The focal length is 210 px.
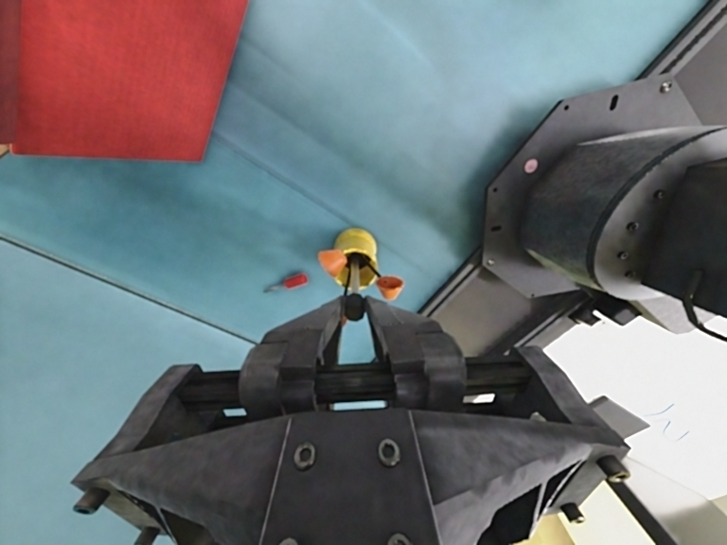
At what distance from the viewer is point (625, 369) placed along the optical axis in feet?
1.272

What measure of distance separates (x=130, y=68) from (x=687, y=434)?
1084 mm

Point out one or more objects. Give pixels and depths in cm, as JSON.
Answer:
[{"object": "rotor", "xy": [359, 259], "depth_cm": 22.9}]

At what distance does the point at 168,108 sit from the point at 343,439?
0.234 meters

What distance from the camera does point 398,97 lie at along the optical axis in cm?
20.1

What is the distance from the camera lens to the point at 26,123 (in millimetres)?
97

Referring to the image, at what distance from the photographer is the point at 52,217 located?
9.40 inches

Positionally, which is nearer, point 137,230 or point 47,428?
point 47,428

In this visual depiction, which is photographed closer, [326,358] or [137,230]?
[326,358]

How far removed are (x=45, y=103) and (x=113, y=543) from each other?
0.287m

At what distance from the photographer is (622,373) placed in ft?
1.287

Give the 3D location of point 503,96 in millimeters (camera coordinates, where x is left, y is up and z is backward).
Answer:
(-133, 168, -203)

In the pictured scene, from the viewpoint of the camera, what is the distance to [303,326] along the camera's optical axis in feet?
0.318

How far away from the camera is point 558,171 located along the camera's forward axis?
0.629 feet

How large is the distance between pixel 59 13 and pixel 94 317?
294mm

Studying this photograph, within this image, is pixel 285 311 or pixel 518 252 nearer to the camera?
pixel 518 252

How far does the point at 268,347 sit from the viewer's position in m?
0.084

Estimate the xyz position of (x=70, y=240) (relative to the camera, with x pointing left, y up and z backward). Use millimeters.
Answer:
(346, 37, -251)
